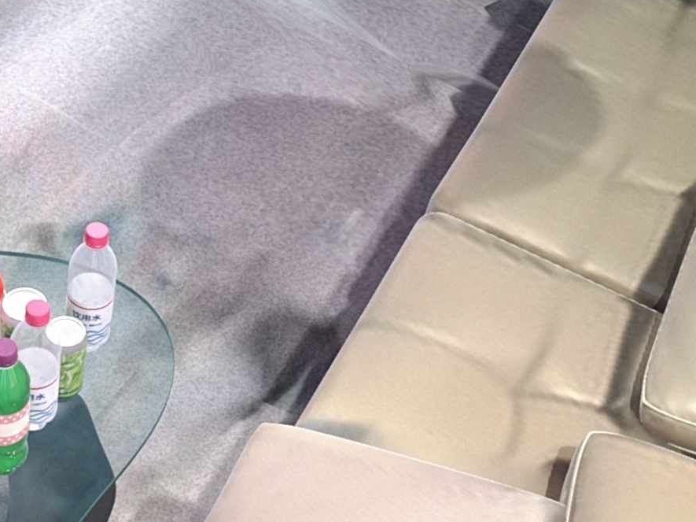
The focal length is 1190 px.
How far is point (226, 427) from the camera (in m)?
2.107
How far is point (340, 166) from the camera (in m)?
2.642
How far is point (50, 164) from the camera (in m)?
2.475
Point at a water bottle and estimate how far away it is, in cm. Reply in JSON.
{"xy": [94, 279], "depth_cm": 155.9}
